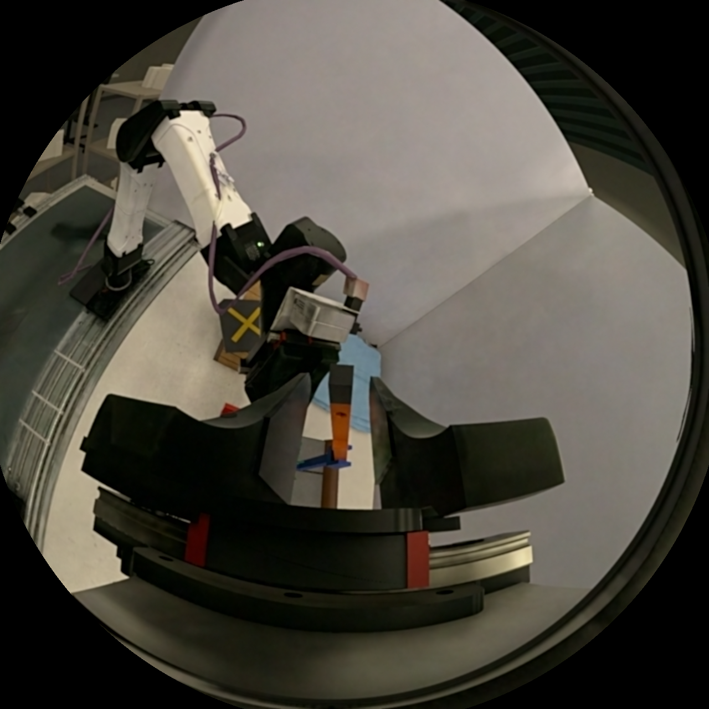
Between point (326, 495) and point (459, 192), the lens is nearest to point (326, 495).
From where the picture was taken, point (444, 291) is about 786mm away.
The picture puts point (156, 144) at a depth of 164mm.
The z-distance from the camera to point (231, 392) is 516mm.
Measured in 3D, the distance from point (444, 291) to point (231, 392) is 690mm.
In camera coordinates, point (590, 320) has a depth of 372mm.
